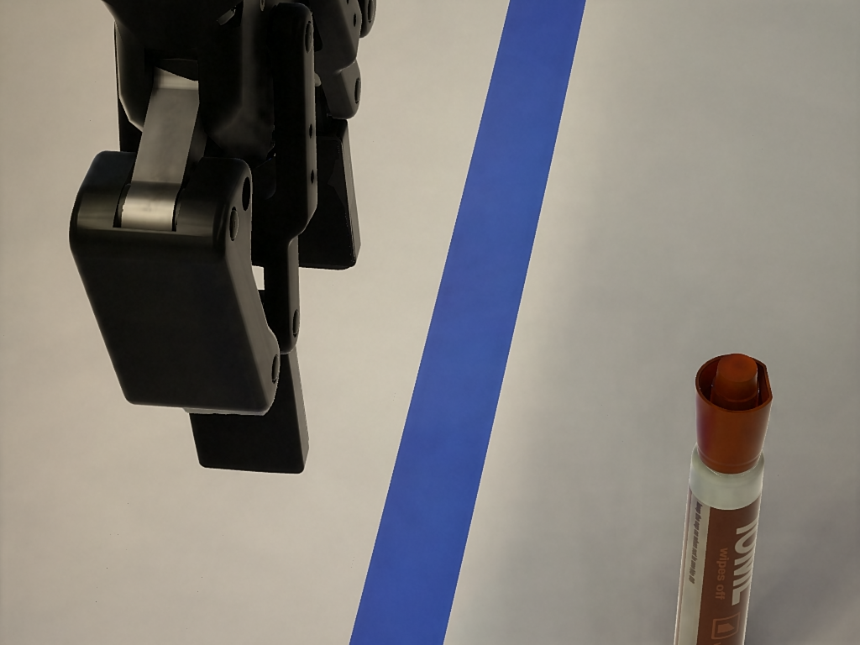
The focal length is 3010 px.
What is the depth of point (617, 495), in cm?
81.6
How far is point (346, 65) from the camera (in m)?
0.59
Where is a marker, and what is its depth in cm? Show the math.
Pixel: (724, 531)
Opposite edges: (682, 543), (754, 550)
Size in pixels = sqrt((754 - 682)**2 + (550 - 543)**2) = 72 px
True size ~ 1.7 cm
Depth = focal length * true size / size in pixels = 3010 * 1.7 / 72 = 71.1 cm
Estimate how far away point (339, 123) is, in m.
0.62
